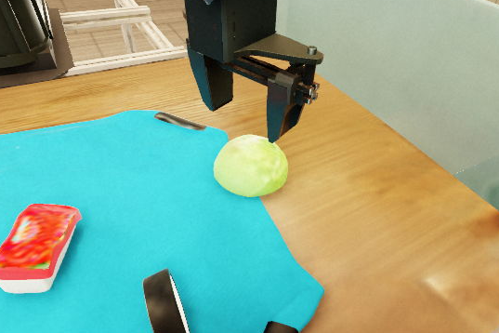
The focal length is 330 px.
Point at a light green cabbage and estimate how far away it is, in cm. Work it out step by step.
Position in the image: (243, 169)
Opposite edges: (213, 166), (288, 166)
Span in the image = 288 - 213 = 75 px
Actual span ≈ 6.1 cm
Depth = focal length · actual span / span in the image = 330 · 6.1 / 75 = 26.8 cm
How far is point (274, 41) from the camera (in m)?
0.190
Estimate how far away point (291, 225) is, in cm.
24.8
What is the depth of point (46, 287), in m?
0.191
